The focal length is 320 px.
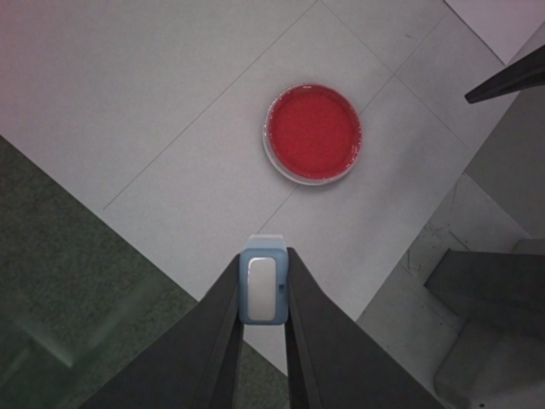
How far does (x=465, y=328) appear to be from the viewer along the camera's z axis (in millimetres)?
790

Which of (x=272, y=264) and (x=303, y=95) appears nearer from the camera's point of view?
(x=272, y=264)

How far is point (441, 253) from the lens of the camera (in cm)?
80.9

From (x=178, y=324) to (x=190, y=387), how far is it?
0.062 ft

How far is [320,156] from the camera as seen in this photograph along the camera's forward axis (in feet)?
0.809

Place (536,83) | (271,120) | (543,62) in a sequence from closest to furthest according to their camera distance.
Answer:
(543,62)
(536,83)
(271,120)

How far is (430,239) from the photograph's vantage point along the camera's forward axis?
0.803 meters

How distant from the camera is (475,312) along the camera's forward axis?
0.703 metres

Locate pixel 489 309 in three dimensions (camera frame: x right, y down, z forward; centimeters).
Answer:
(43.4, 20.9, 63.6)

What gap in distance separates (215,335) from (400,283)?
0.798 metres

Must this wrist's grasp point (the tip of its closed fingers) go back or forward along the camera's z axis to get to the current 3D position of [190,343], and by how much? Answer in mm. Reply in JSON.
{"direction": "back", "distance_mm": 53}

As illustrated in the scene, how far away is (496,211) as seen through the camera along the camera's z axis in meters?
0.853

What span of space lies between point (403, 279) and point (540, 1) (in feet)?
1.973

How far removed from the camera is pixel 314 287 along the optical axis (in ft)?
0.262

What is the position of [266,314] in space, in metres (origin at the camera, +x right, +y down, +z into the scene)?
(-0.002, 0.031, 0.090)

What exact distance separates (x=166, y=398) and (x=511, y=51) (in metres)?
0.402

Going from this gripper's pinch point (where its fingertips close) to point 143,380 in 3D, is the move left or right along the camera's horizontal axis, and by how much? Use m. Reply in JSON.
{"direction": "left", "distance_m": 0.019}

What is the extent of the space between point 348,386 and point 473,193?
951 mm

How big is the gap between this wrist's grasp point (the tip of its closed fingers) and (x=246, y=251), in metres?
0.025

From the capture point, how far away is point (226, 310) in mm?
75

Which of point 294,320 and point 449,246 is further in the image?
point 449,246

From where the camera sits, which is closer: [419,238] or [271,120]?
[271,120]

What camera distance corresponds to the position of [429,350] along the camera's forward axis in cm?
77.2

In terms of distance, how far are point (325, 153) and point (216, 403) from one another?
0.637 ft

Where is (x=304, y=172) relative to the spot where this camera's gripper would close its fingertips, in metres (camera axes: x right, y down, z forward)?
(0.026, -0.045, 0.125)

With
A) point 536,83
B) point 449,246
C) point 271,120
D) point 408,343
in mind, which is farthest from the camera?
point 449,246

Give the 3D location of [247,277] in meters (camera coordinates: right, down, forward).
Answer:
(-0.007, 0.021, 0.090)
